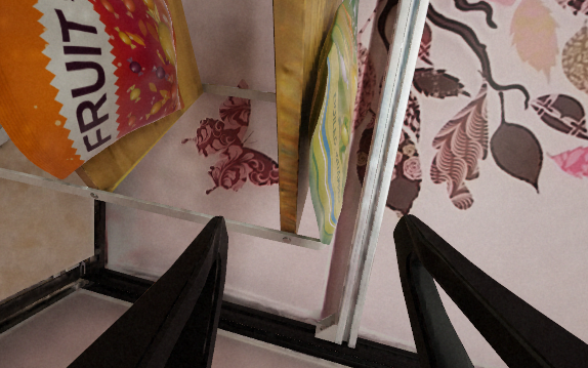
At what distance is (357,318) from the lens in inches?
14.92

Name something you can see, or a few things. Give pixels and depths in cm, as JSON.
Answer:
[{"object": "green yellow candy bag", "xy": [330, 146], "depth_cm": 15.8}]

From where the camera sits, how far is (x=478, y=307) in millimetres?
67

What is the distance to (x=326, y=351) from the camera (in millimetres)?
400

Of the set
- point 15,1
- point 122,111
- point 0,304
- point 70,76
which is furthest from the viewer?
point 0,304

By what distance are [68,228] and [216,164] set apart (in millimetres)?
227

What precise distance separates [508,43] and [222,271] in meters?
0.421

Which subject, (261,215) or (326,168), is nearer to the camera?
(326,168)

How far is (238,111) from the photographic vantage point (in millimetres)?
415

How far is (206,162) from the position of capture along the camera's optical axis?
437 millimetres

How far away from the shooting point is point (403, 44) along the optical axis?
0.322 metres

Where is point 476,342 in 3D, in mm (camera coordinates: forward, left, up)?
(398, -268, -233)

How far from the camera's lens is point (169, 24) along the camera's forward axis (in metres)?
0.221

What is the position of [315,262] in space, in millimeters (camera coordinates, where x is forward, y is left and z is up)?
(429, -33, -127)

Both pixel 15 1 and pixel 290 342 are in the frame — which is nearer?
pixel 15 1

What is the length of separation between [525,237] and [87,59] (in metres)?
0.502

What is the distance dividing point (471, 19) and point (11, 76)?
0.446 meters

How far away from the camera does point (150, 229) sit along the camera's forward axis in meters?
0.473
